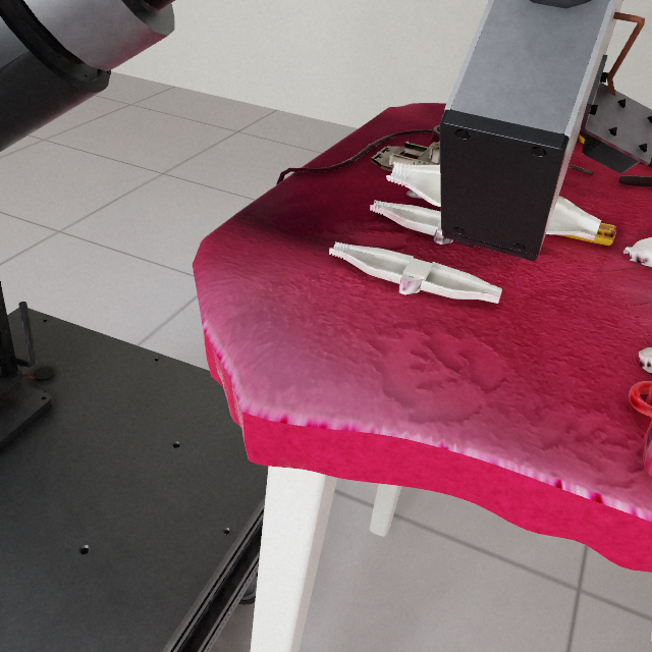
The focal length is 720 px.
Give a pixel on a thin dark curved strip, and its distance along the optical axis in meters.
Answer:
[300,170], 0.664 meters

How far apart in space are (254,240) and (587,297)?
253 millimetres

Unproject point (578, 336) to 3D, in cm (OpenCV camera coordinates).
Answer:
(17.0, 0.7, 48.3)

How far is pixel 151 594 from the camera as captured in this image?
760mm

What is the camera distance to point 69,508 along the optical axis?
0.84 m

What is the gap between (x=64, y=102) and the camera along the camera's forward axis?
0.590 ft

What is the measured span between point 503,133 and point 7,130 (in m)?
0.15

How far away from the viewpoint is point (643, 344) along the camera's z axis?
48.2cm

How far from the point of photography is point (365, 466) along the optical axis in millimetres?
418

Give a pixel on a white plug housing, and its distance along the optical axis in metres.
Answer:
[430, 180], 0.442 metres

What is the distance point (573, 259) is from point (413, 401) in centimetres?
24.2

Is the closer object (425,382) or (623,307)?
(425,382)

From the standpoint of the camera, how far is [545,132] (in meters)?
0.24

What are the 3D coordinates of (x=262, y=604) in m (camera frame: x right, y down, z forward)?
(-0.060, 0.264, 0.677)

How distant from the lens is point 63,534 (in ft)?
2.67

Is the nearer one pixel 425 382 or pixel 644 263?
pixel 425 382

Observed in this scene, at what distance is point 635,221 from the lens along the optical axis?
64.7cm

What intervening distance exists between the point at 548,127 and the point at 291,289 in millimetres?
279

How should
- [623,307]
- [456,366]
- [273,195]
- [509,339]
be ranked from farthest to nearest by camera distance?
[273,195], [623,307], [509,339], [456,366]
